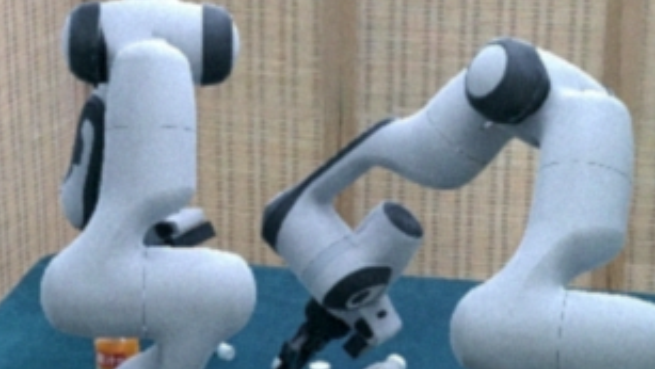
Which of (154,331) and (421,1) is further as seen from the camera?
(421,1)

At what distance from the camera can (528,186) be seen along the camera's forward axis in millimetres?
3302

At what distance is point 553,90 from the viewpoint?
7.142ft

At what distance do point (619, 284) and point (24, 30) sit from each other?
1.158m

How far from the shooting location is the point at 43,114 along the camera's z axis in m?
3.332

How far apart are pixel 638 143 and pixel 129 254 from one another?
134.5 centimetres

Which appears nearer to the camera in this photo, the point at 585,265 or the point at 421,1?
the point at 585,265

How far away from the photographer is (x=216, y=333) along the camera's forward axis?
7.121ft

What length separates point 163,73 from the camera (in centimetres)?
218.0

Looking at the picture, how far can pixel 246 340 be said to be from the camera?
2863 mm

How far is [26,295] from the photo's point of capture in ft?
9.912

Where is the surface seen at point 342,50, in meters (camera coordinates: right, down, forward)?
(0.026, -0.237, 3.268)

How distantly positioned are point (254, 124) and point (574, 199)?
1.348 m

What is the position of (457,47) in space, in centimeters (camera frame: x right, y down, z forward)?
(22.7, -23.9, 324.0)

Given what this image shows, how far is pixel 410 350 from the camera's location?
2829mm

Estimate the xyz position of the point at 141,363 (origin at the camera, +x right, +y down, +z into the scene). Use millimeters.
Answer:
(-224, 217, 2217)

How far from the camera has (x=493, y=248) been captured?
334.9cm

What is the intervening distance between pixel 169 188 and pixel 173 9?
249 mm

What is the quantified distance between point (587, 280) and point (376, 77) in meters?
0.532

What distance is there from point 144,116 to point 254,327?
80.9 cm
